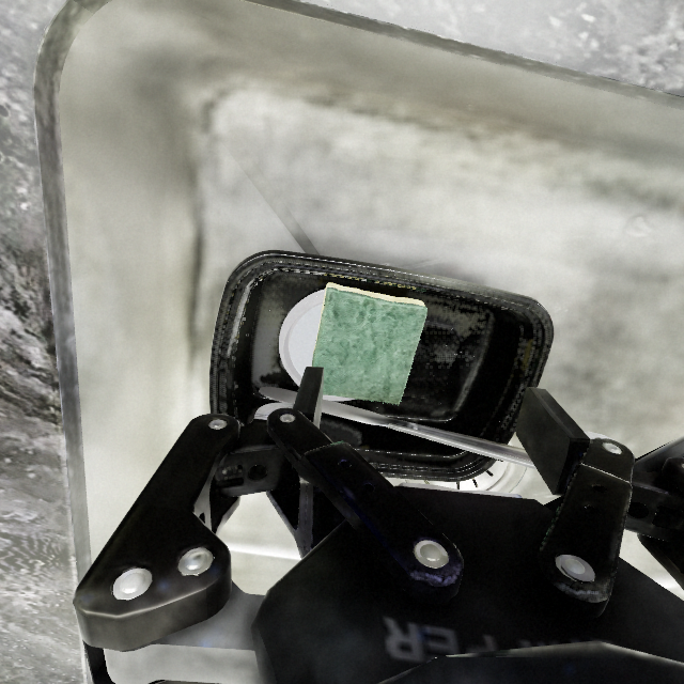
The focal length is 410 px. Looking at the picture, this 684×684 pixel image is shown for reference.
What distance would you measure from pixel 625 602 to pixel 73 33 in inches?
7.91

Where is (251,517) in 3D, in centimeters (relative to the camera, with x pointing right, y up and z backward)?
(-8.4, -16.4, -37.9)

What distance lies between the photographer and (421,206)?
0.903ft

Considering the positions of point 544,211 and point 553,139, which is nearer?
point 553,139

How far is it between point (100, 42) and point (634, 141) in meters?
0.25

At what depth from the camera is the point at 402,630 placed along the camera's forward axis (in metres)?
0.07

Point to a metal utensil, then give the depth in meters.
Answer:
(480,447), 0.293 meters

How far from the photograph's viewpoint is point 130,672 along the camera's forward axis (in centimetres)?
6.7

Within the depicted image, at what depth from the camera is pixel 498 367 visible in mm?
309

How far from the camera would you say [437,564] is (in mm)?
70

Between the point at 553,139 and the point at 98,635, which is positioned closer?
the point at 98,635

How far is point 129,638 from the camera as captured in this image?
6.4 cm

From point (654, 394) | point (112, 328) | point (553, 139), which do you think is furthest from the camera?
point (654, 394)

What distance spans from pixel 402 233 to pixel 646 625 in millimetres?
247

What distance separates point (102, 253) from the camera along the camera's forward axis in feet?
0.60

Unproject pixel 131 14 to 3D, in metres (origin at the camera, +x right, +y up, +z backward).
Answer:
(-0.073, 0.114, -0.141)

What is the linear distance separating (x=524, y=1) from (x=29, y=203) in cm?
16.5

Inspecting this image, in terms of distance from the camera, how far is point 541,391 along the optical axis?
153 mm
